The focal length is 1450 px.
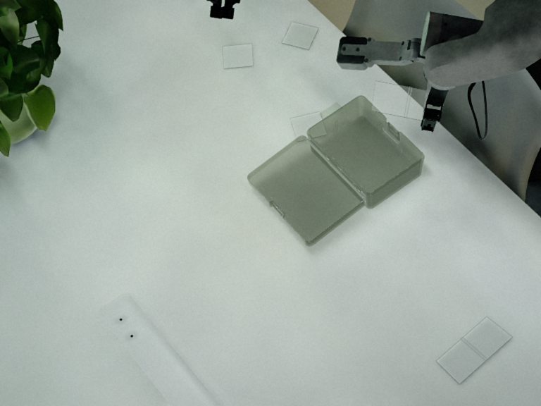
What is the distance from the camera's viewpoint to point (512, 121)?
2.206 metres

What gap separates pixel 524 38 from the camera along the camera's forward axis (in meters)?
1.815

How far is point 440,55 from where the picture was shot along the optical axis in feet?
6.120

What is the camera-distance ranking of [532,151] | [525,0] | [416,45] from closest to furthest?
[525,0] → [416,45] → [532,151]

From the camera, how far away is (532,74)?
2.517 m

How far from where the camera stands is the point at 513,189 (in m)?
2.248

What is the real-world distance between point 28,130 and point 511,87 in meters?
0.769

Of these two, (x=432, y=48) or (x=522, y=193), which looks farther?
(x=522, y=193)

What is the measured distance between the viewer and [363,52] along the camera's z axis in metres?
2.018

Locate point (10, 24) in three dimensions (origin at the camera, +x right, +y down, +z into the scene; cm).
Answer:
(-38.2, -26.3, 213.7)

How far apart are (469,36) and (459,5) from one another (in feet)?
1.298

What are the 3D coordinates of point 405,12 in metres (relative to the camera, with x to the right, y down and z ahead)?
(0.216, -0.305, 2.318)

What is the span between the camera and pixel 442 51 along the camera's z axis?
6.118 feet

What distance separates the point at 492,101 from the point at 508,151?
8.1 cm

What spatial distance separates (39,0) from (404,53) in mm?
581

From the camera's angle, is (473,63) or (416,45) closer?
(473,63)

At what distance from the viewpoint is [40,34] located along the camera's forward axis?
218.3cm
